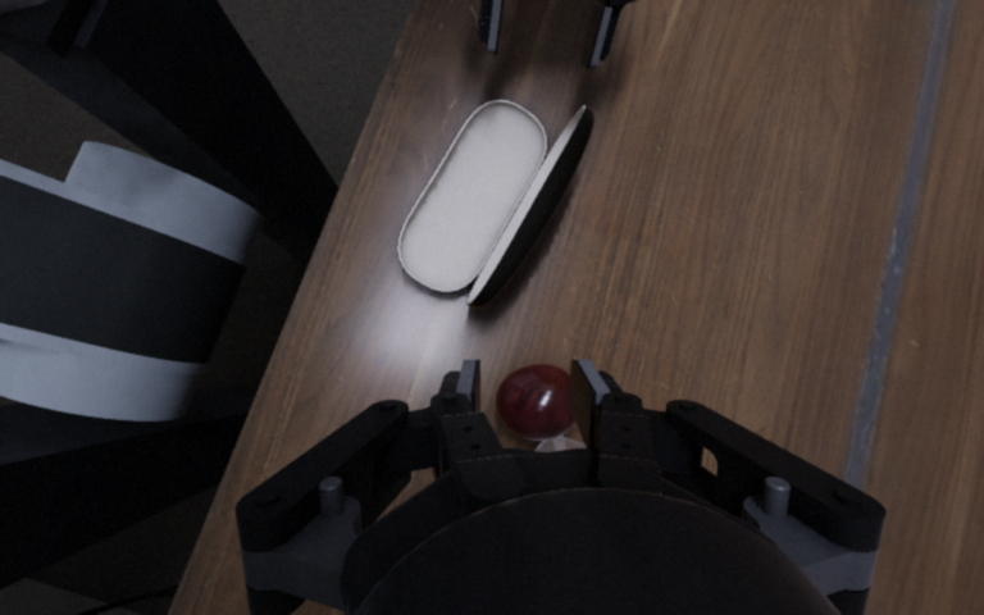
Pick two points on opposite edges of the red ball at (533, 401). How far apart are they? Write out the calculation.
Physical span ≈ 5.2 cm
Opposite edges: (529, 365), (538, 440)
Apparent span = √((538 - 529)² + (440 - 365)²) = 76 px
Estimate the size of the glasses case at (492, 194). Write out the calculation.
Physical span ≈ 16.4 cm
Opposite edges: (434, 290), (539, 119)
Apparent span = √((539 - 434)² + (290 - 119)²) = 201 px
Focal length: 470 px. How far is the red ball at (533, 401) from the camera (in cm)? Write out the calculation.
Depth = focal length · physical span / apparent span = 470 · 5.2 / 76 = 32.2 cm
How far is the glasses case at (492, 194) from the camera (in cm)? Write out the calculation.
Depth = focal length · physical span / apparent span = 470 · 16.4 / 201 = 38.3 cm
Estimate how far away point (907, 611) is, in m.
0.371
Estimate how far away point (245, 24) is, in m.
1.307
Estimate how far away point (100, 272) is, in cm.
51.6
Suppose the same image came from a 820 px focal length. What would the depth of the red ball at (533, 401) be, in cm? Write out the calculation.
Depth = focal length · physical span / apparent span = 820 · 5.2 / 76 = 56.1 cm
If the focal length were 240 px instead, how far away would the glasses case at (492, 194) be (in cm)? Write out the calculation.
Depth = focal length · physical span / apparent span = 240 · 16.4 / 201 = 19.6 cm
